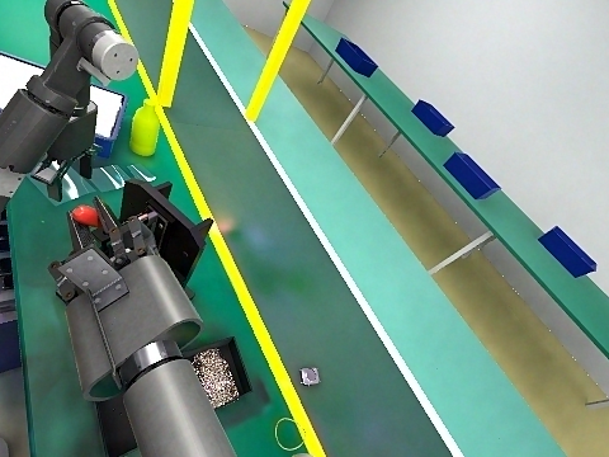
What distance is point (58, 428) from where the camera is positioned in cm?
42.5

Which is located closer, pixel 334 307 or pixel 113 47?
pixel 113 47

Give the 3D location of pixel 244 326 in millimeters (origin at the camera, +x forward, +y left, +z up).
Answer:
(668, 141, -233)

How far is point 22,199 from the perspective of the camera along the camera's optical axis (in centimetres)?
59.5

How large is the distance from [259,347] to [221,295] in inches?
6.01

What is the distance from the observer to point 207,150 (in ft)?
3.274

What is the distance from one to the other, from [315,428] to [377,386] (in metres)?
0.223

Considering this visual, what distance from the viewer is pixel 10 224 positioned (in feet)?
1.829

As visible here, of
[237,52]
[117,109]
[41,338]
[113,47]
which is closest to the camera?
[113,47]

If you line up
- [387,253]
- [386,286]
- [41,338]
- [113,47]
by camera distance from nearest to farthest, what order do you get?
1. [113,47]
2. [41,338]
3. [386,286]
4. [387,253]

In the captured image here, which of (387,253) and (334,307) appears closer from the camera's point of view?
(334,307)

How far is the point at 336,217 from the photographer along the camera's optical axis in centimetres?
114.4

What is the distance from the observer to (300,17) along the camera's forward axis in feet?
3.288

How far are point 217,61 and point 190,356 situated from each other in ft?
4.800

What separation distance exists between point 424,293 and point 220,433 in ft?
3.562

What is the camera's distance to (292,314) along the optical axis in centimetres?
75.8

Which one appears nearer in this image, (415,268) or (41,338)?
(41,338)

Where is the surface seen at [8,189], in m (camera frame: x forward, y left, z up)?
(0.415, 0.435, 0.056)

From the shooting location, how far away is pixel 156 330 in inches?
8.42

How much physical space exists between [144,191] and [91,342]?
27.9cm

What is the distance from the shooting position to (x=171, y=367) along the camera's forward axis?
202 mm

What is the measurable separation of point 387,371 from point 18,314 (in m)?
0.832

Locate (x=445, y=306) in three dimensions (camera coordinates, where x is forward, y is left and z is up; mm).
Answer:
(1146, -574, -317)
